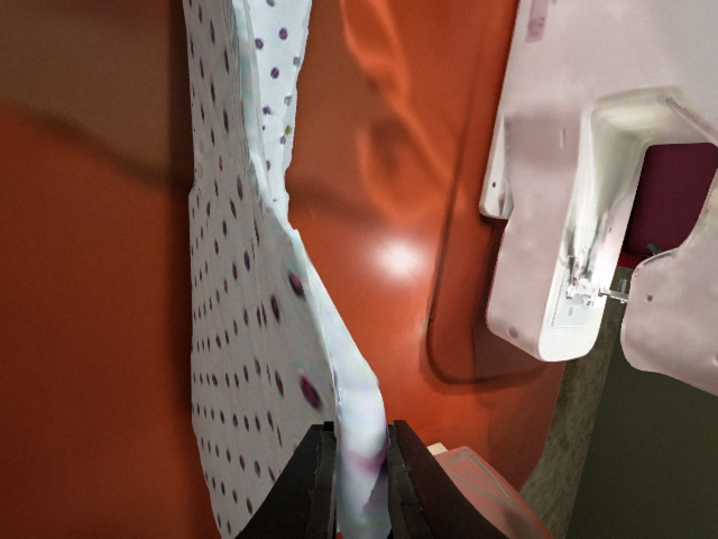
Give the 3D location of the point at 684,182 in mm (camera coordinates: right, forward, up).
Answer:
(843, 1184, 225)

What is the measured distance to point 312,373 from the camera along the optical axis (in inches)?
4.29

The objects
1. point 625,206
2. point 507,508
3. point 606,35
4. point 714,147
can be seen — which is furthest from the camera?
point 714,147

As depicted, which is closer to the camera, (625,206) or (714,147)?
(625,206)

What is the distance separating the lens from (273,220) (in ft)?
0.33

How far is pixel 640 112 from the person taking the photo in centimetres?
39.6

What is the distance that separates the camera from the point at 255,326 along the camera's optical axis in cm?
17.0

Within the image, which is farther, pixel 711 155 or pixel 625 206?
pixel 711 155

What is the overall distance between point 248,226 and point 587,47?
0.39 meters

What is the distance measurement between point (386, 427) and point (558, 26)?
0.47 metres

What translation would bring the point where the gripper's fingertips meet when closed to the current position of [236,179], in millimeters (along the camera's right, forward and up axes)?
(-42, 61, 67)

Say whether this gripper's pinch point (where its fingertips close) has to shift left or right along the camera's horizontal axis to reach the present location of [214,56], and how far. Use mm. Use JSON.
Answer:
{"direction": "left", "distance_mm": 48}

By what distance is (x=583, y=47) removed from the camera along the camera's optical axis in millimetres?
409

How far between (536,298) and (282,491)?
0.42 meters

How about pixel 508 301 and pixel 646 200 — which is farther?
pixel 646 200

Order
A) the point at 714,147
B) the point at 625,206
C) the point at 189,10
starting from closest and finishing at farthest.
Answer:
1. the point at 189,10
2. the point at 625,206
3. the point at 714,147

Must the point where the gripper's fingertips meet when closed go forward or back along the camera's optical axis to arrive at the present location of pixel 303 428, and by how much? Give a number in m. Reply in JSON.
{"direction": "forward", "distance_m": 0.029}

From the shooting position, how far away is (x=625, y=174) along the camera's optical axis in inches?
18.67

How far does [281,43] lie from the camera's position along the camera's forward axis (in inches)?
12.24

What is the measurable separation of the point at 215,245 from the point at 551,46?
0.39m

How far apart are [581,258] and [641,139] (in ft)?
0.47

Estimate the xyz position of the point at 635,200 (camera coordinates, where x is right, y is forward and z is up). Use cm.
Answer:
(79.2, 131.1, 19.8)

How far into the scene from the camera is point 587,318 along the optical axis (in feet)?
1.61

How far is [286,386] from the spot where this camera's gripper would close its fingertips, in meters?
0.04

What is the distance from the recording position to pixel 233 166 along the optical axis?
0.15 meters

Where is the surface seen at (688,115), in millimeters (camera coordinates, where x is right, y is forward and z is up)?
(252, 351, 118)

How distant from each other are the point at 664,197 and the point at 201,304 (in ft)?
4.37
